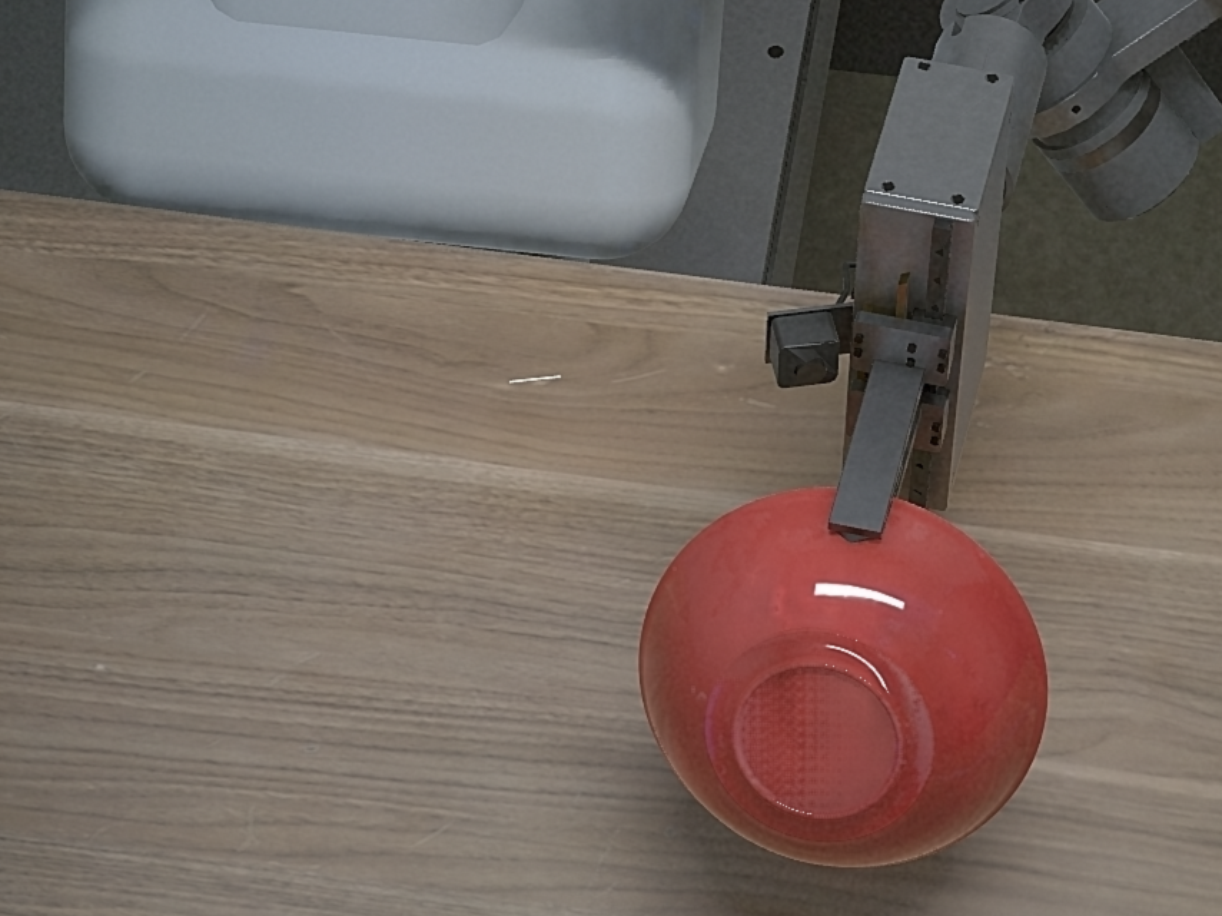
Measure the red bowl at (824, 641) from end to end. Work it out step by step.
Actual span ≈ 15.5 cm
Edges: (698, 532), (987, 821)
Span in pixels = sqrt((987 - 698)^2 + (821 - 532)^2) = 409 px
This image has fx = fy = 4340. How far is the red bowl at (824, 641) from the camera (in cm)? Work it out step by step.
Distance = focal length * actual span / span in pixels = 4340 * 15.5 / 409 = 164.5 cm
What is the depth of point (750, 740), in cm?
161.8
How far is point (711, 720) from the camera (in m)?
1.620
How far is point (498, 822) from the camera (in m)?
1.722
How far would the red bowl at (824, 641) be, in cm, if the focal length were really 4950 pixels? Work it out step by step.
Distance = focal length * actual span / span in pixels = 4950 * 15.5 / 409 = 187.6 cm
